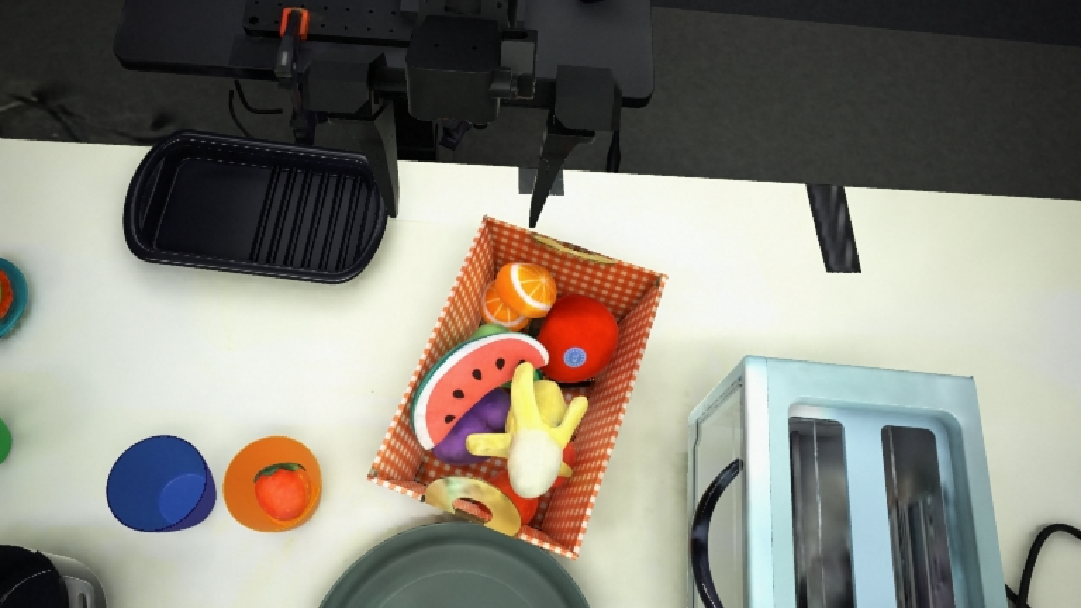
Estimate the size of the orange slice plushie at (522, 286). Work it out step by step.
Actual size ≈ 5.9 cm
Edge pixels: (498, 274), (554, 302)
Size in the image = √((554 − 498)² + (302 − 274)²) = 63 px
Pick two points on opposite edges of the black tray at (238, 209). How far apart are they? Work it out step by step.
Actual size ≈ 25.9 cm
Edge pixels: (126, 190), (387, 223)
Size in the image = √((387 − 126)² + (223 − 190)²) = 263 px
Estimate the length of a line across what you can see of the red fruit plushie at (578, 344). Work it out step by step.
Actual size ≈ 7.5 cm
Edge pixels: (550, 308), (599, 371)
Size in the image = √((599 − 550)² + (371 − 308)²) = 80 px
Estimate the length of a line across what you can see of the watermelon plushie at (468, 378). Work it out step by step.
Actual size ≈ 12.4 cm
Edge pixels: (411, 421), (528, 335)
Size in the image = √((528 − 411)² + (421 − 335)²) = 145 px
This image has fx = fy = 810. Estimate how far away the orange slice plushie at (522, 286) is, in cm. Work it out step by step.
Depth = focal length × actual size ÷ size in the image = 810 × 5.9 ÷ 63 = 75.9 cm
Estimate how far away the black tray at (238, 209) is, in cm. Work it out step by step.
Depth = focal length × actual size ÷ size in the image = 810 × 25.9 ÷ 263 = 79.8 cm
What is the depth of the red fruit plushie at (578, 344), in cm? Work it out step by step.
Depth = focal length × actual size ÷ size in the image = 810 × 7.5 ÷ 80 = 75.9 cm
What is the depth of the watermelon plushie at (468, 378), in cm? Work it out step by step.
Depth = focal length × actual size ÷ size in the image = 810 × 12.4 ÷ 145 = 69.3 cm
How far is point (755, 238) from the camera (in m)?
0.886
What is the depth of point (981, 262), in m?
0.899
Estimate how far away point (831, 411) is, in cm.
61.8
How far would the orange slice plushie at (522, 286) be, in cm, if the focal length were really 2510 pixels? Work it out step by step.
Depth = focal length × actual size ÷ size in the image = 2510 × 5.9 ÷ 63 = 235.1 cm
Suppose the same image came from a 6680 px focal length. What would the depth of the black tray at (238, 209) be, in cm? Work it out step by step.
Depth = focal length × actual size ÷ size in the image = 6680 × 25.9 ÷ 263 = 657.8 cm
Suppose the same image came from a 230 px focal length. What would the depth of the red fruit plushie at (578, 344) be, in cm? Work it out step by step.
Depth = focal length × actual size ÷ size in the image = 230 × 7.5 ÷ 80 = 21.6 cm
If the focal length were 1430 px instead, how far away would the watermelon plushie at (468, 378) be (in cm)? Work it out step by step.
Depth = focal length × actual size ÷ size in the image = 1430 × 12.4 ÷ 145 = 122.3 cm
